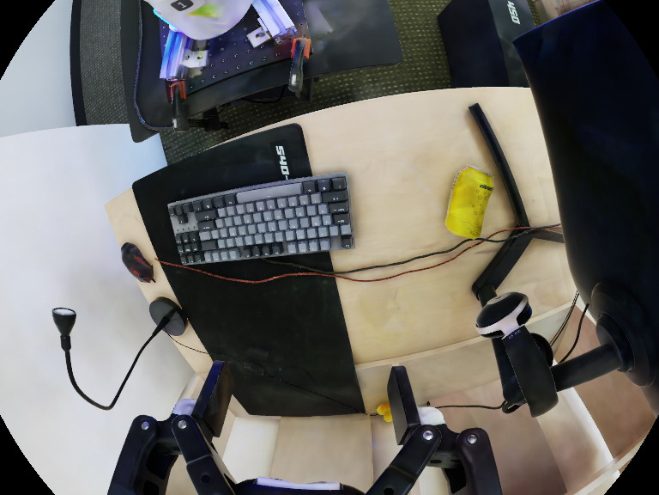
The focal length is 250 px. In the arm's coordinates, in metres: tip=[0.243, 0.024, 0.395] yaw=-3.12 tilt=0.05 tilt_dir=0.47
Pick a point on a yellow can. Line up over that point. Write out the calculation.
Yellow can: at (467, 204)
Where the gripper would land: (331, 210)
Gap right in the image ≈ 0.228 m
Gap up in the image ≈ 0.027 m
Image right, in the arm's axes = (cos(yaw), sin(yaw)) = (cos(-3.12), sin(-3.12)) = (-1.000, -0.022)
Image up, in the arm's axes = (-sin(yaw), cos(yaw)) = (0.022, -1.000)
Move = gap right · image right + gap up · image up = 0.228 · (-1.000, -0.022) + 0.027 · (0.022, -1.000) = (-0.227, -0.032) m
Target = tip + move = (0.243, 0.024) + (-0.227, -0.032) = (0.016, -0.008) m
Length of the move = √((-0.227)² + (-0.032)²) = 0.229 m
Lined up already (within 0.02 m)? 0.229 ≥ 0.02, so no
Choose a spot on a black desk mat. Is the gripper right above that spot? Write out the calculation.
Black desk mat: at (298, 325)
Where the gripper would land: (331, 210)
Gap right in the image ≈ -0.075 m
Gap up in the image ≈ -0.273 m
Image right, in the arm's axes = (cos(yaw), sin(yaw)) = (cos(-3.12), sin(-3.12)) = (-1.000, -0.022)
Image up, in the arm's axes = (-sin(yaw), cos(yaw)) = (0.022, -1.000)
Move = gap right · image right + gap up · image up = -0.075 · (-1.000, -0.022) + (-0.273) · (0.022, -1.000) = (0.069, 0.275) m
Target = tip + move = (0.243, 0.024) + (0.069, 0.275) = (0.312, 0.299) m
Length of the move = √(0.069² + 0.275²) = 0.284 m
Lined up (within 0.02 m)? 0.284 ≥ 0.02, so no
